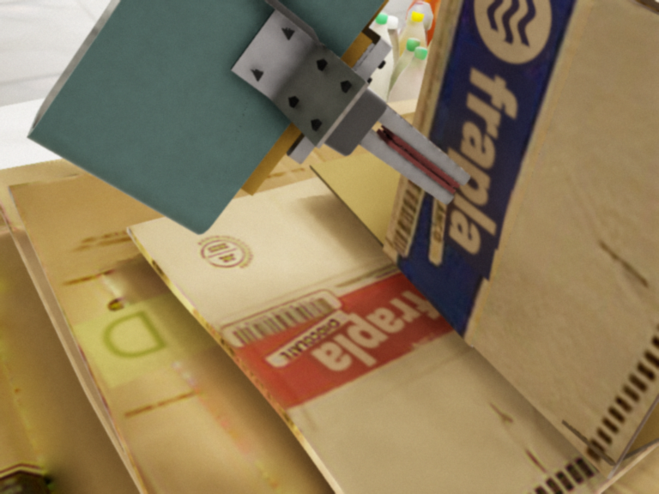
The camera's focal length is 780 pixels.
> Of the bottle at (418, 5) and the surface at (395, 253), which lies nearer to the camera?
surface at (395, 253)
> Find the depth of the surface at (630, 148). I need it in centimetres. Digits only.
28.7
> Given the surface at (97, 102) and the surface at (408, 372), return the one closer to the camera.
surface at (97, 102)
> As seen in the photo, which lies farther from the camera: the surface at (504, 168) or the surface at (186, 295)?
surface at (186, 295)
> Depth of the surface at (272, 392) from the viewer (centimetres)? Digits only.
37.0
